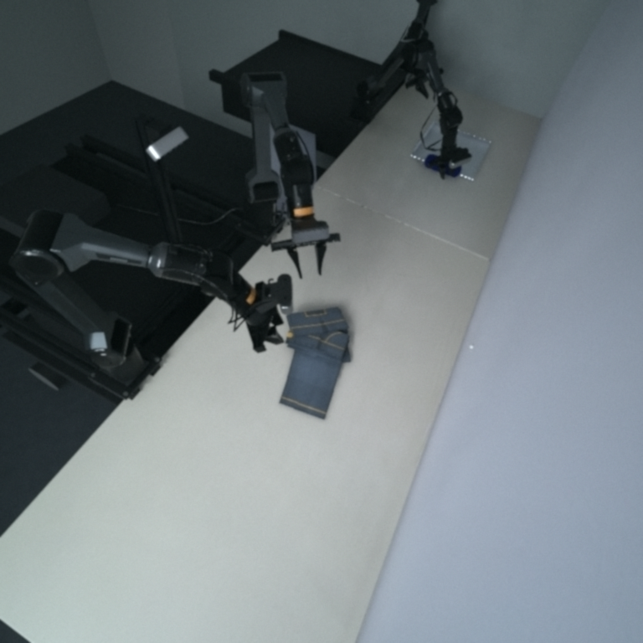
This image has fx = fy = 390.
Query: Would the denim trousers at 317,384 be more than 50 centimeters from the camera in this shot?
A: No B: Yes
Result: B: Yes
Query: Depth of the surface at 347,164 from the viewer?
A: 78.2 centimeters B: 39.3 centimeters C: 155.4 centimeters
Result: C: 155.4 centimeters
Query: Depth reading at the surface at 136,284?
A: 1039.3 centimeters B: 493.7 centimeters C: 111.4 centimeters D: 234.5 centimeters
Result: C: 111.4 centimeters
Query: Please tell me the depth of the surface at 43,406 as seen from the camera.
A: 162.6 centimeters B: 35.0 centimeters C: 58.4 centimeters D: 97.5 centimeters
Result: A: 162.6 centimeters
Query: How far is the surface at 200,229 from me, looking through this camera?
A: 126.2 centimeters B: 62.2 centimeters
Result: A: 126.2 centimeters
